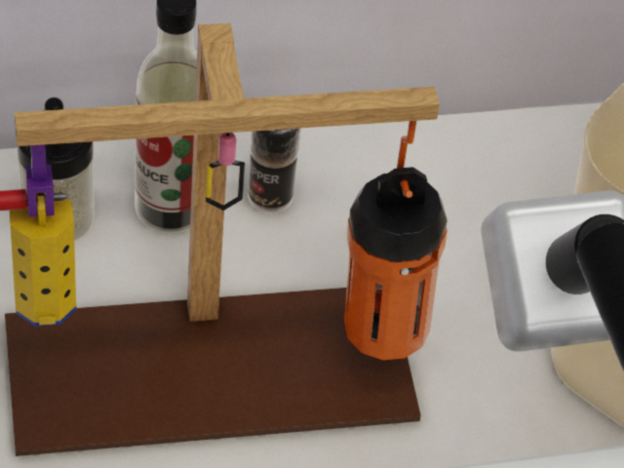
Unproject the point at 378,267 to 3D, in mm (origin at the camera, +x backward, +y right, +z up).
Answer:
(-1606, 51, -26)

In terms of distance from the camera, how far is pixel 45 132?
4.807 feet

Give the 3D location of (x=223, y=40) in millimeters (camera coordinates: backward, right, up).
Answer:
(-1532, -64, 140)

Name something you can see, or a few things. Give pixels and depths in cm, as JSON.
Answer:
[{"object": "orange canister", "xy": [409, 316], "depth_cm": 165.5}, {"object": "black domed lid", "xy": [385, 228], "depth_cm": 158.2}, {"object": "wooden hanging rack", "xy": [60, 375], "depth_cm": 173.0}]

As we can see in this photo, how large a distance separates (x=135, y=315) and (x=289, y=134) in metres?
0.20

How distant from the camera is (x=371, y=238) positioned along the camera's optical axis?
5.209ft

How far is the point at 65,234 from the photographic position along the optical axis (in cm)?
154.0

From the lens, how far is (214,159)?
162.6cm

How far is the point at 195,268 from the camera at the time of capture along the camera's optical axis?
1.72m

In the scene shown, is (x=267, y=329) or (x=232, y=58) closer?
(x=232, y=58)

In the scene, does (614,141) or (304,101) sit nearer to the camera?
(304,101)

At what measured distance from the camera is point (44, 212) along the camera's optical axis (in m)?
1.52

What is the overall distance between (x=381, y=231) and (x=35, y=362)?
0.34m

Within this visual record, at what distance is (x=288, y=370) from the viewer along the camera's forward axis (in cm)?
175.0

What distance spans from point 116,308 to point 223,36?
0.34 metres

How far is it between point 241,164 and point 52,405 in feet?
1.00

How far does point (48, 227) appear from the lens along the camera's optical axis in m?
1.53

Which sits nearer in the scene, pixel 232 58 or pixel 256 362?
pixel 232 58
